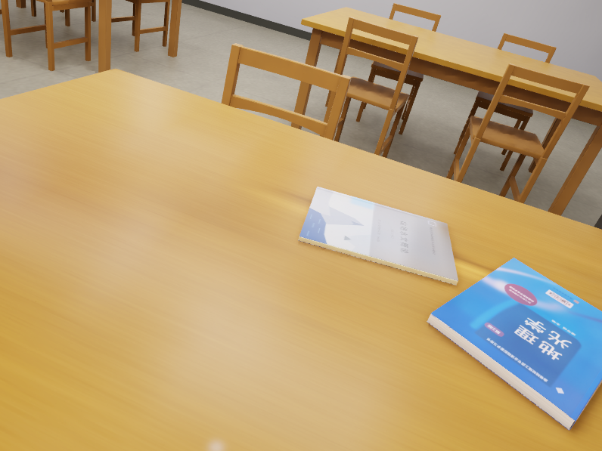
1. Depth reading at point 348,357 in metres? Answer in a sentence.
I'd estimate 0.59 m.
2. Seen from the camera, which is farther off, the wooden chair @ 330,81 or the blue textbook @ 501,330? Answer in a sentence.
The wooden chair, it's more distant.
3. At what distance from the camera does point 272,267 appear in metres? Tell me briefly.
Around 0.71 m.
4. Who's farther from the camera here, point 448,379 or point 386,277? Answer in a sentence.
Point 386,277 is farther.
5. Figure out whether point 310,204 or point 467,359 is nearer the camera. Answer in a sentence.
Point 467,359 is closest.
6. I'd like the distance from the camera to point 514,350. (in metres) Tell me briefly.
0.65 m from the camera.
